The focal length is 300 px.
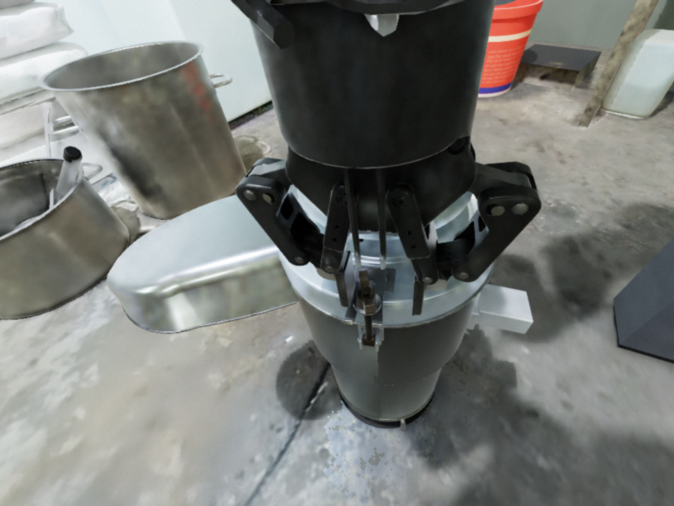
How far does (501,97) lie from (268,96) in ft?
3.650

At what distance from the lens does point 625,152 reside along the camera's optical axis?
3.288 ft

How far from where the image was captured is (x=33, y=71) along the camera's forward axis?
931 millimetres

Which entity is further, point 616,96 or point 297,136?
point 616,96

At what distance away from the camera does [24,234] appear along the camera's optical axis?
708 mm

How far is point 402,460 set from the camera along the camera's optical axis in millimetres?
506

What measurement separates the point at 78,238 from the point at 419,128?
0.976 metres

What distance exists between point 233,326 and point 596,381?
0.752 metres

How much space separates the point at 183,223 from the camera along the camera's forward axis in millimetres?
312

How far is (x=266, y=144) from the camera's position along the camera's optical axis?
52.10 inches

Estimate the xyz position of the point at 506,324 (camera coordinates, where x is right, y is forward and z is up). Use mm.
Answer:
(207, 359, -87)

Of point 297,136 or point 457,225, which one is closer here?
point 297,136

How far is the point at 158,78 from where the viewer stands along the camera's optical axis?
0.767 m

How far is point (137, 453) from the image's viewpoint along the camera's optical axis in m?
0.571

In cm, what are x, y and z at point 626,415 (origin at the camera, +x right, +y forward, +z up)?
(50.4, 50.2, -28.2)

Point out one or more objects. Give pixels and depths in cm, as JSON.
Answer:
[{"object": "steel ladle", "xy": [66, 185], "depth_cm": 79.7}, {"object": "steel pot", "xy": [112, 100], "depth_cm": 75.5}]

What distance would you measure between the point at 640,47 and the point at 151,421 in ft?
6.002

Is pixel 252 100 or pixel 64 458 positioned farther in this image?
pixel 252 100
